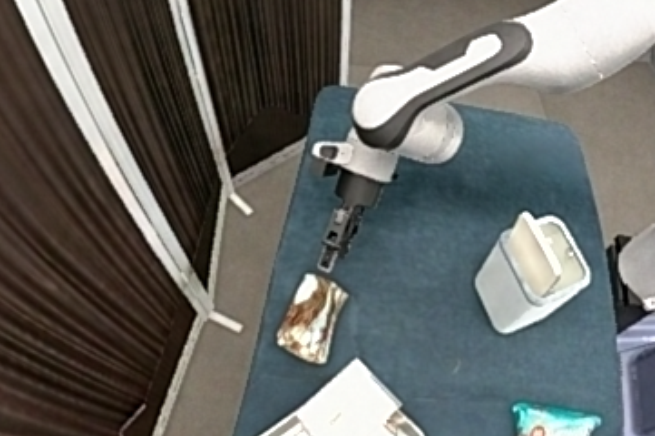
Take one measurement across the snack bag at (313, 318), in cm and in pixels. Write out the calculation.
Real size ≈ 8.2 cm
Opposite edges: (290, 307), (333, 328)
Size in the image = sqrt((333 - 290)^2 + (328 - 307)^2) = 48 px
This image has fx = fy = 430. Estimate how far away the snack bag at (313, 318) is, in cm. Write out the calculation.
Depth = focal length * real size / size in the image = 430 * 8.2 / 48 = 73.5 cm
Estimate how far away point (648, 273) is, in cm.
67.5
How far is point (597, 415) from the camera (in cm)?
60.6
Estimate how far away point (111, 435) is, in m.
0.936
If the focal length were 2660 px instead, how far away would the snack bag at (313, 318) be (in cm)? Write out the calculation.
Depth = focal length * real size / size in the image = 2660 * 8.2 / 48 = 454.4 cm
